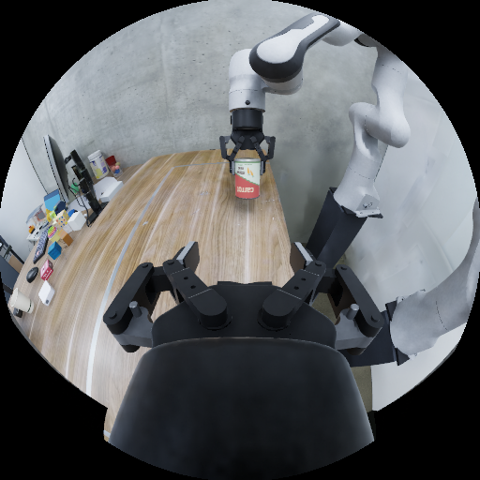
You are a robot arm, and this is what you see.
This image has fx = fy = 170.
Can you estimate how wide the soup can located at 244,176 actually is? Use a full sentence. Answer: A gripper closing on the soup can located at 244,176 needs an opening of about 60 millimetres.
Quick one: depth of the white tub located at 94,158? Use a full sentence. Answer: The depth at the white tub located at 94,158 is 759 millimetres.
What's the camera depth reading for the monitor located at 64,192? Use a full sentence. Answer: Looking through the camera, the monitor located at 64,192 is about 470 millimetres away.
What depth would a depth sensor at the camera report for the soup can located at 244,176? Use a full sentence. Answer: The soup can located at 244,176 lies at roughly 385 millimetres from the camera.
